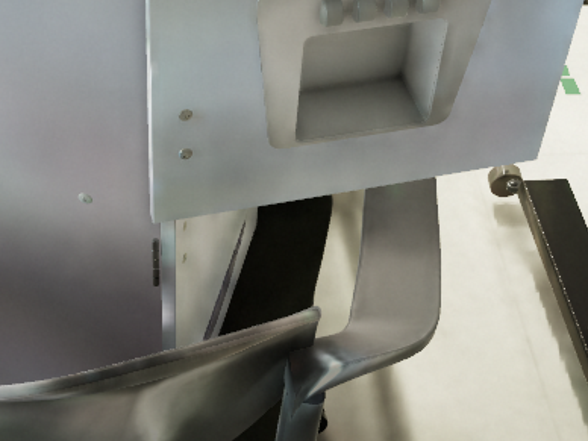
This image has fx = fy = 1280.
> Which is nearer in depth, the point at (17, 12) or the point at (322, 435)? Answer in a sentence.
The point at (17, 12) is the nearer one.
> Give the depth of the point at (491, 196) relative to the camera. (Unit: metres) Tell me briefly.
Roughly 1.901 meters from the viewpoint.
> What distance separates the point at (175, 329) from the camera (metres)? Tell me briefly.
Close to 0.877 meters.
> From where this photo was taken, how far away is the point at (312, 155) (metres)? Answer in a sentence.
The camera is 0.772 meters from the point at (312, 155).
